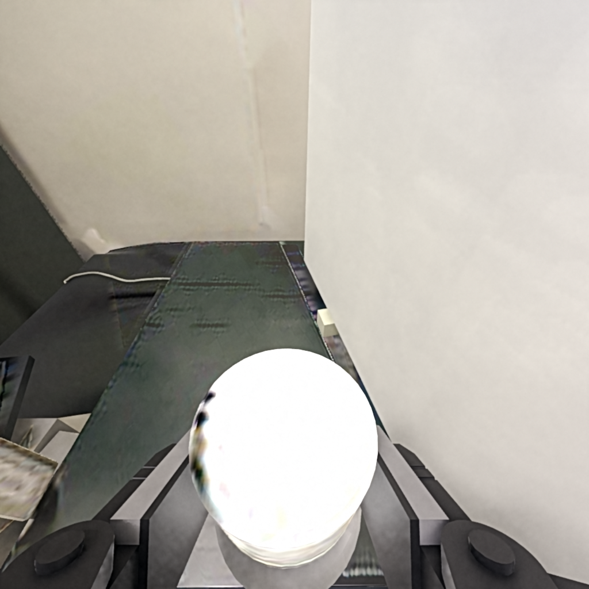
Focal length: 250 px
Tell me the distance between the camera and the point at column 77, row 253. Answer in a sentence. Answer: The point at column 77, row 253 sits 932 mm from the camera.
Which object lies further away from the lens, the point at column 134, row 105 or the point at column 402, row 576? Answer in a sentence. Answer: In this photo, of the point at column 134, row 105 and the point at column 402, row 576, the more distant one is the point at column 134, row 105.
Say whether the point at column 544, row 328 is located less than 200 mm from the camera that shot this. Answer yes or no. Answer: yes
What depth does the camera see the point at column 123, row 233 at? Answer in a sentence. Answer: The point at column 123, row 233 has a depth from the camera of 895 mm.
In the actual world, the point at column 134, row 105 is how far from the point at column 77, row 253? Answer in a sentence. Answer: The segment joining the point at column 134, row 105 and the point at column 77, row 253 has a length of 590 mm.
camera to the point at column 326, row 301 distance pls
Answer in a sentence. Answer: The estimated depth of the point at column 326, row 301 from the camera is 347 mm.
What distance separates the point at column 276, row 144 from the camera? Answer in a sentence. Answer: From where the picture was taken, the point at column 276, row 144 is about 752 mm away.
